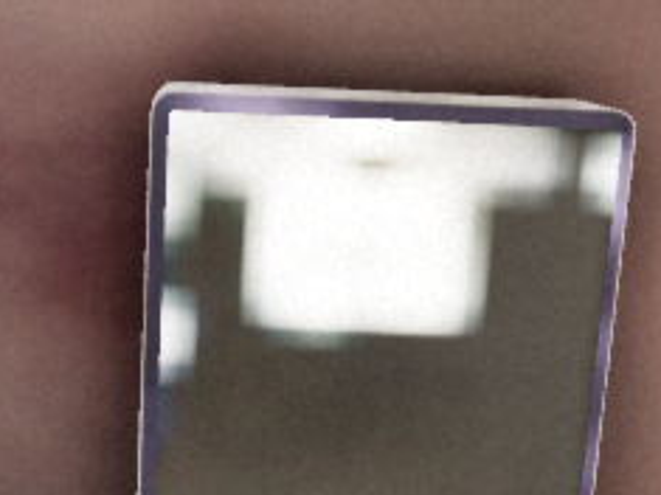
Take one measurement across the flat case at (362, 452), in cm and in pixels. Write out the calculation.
True size: about 5.1 cm
Opposite edges: (138, 444), (595, 461)
Size in the image = sqrt((595 - 138)^2 + (461 - 444)^2) = 457 px
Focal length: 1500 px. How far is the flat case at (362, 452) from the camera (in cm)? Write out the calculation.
Depth = focal length * true size / size in the image = 1500 * 5.1 / 457 = 16.7 cm
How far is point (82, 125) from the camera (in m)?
0.179
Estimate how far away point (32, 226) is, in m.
0.182
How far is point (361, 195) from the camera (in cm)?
16.0
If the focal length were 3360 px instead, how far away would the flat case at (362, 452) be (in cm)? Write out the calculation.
Depth = focal length * true size / size in the image = 3360 * 5.1 / 457 = 37.5 cm
